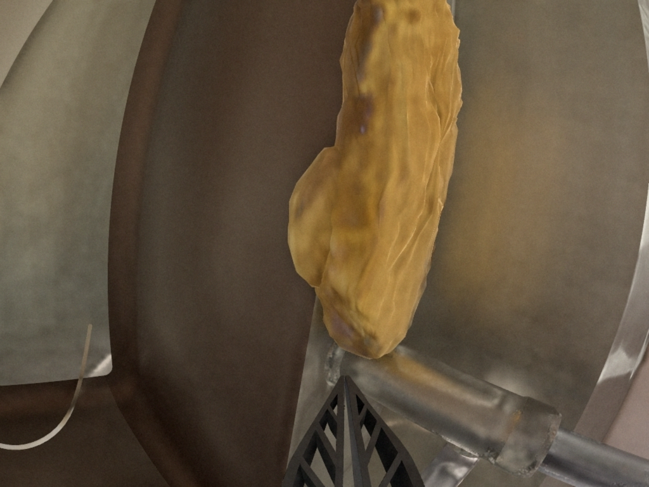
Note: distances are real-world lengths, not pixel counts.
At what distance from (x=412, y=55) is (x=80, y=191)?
0.28m

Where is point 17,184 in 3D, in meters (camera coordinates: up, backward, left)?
(0.049, -0.190, 0.256)

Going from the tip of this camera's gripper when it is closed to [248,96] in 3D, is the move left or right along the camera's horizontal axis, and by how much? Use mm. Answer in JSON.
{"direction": "left", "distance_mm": 45}

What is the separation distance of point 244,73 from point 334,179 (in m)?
0.10

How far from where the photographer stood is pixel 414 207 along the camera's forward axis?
96mm

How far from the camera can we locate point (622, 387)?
0.368 ft

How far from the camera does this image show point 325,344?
0.13 meters

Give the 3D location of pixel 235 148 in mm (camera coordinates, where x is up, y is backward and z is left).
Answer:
(46, -154, 44)

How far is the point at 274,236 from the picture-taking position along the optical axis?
13.2 centimetres

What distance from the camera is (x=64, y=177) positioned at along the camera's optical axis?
221 millimetres

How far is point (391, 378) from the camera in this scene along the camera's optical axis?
116mm

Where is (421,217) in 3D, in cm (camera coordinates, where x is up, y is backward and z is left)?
(0.8, -10.3, -3.1)

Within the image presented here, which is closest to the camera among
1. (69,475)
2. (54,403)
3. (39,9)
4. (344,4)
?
(344,4)

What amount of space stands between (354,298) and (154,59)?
0.963 feet

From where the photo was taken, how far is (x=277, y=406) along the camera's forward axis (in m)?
0.13

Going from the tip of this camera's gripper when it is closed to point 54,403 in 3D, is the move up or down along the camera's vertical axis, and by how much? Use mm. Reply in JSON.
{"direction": "down", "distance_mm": 110}

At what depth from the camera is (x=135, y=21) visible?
22.4cm

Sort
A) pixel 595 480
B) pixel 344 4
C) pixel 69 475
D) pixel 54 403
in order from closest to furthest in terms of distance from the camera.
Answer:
pixel 595 480 < pixel 344 4 < pixel 69 475 < pixel 54 403

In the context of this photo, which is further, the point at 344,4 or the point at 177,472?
the point at 177,472

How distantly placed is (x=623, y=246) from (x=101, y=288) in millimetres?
380

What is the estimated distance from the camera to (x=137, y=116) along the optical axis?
254mm

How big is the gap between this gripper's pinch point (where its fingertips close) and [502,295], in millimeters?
84

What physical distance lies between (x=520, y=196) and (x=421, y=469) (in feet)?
0.54

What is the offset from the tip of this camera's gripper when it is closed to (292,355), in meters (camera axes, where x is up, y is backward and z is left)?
(0.007, -0.007, 0.020)

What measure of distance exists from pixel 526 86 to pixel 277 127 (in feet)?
0.40

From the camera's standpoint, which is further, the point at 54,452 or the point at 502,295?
the point at 54,452
